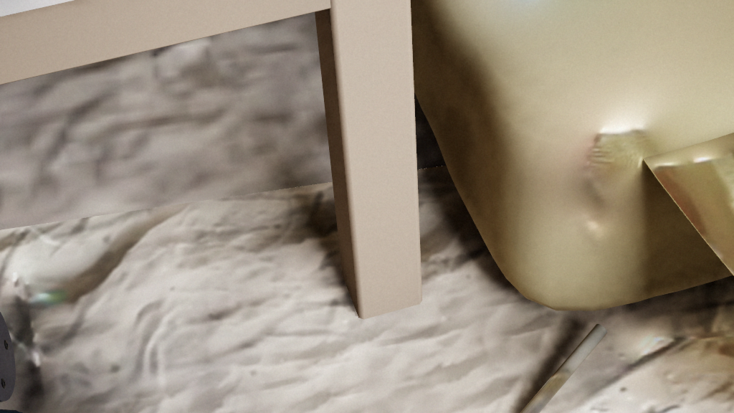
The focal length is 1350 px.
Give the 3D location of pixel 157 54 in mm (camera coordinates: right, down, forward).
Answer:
(-260, -189, 1668)

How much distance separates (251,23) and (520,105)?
26.5 centimetres

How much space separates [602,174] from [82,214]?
23.95 inches

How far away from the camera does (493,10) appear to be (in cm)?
126.9

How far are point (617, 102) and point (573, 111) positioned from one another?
3.9 cm

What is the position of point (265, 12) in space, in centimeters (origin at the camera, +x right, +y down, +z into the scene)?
(-8.0, -15.3, 106.2)

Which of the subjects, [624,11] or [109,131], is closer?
[624,11]

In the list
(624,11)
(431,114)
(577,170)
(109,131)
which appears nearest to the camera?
(577,170)

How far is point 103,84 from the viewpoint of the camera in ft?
5.36

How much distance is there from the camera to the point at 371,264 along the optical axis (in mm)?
1306

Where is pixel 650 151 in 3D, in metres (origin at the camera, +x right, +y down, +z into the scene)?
(0.245, -0.047, 1.162)

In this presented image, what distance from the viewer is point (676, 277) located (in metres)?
1.29

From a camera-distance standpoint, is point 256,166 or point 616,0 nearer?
point 616,0

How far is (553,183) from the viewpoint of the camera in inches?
46.34

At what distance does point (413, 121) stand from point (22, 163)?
56.3 centimetres

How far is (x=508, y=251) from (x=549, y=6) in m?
0.23

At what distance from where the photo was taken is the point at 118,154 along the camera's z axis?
1.55m

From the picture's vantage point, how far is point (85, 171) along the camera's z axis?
1.53 m

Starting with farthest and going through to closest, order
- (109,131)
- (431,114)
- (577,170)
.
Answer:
1. (109,131)
2. (431,114)
3. (577,170)

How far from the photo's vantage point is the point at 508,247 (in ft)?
4.17

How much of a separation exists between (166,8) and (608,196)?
42.2cm

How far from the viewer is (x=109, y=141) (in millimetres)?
1563

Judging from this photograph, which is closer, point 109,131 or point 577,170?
point 577,170
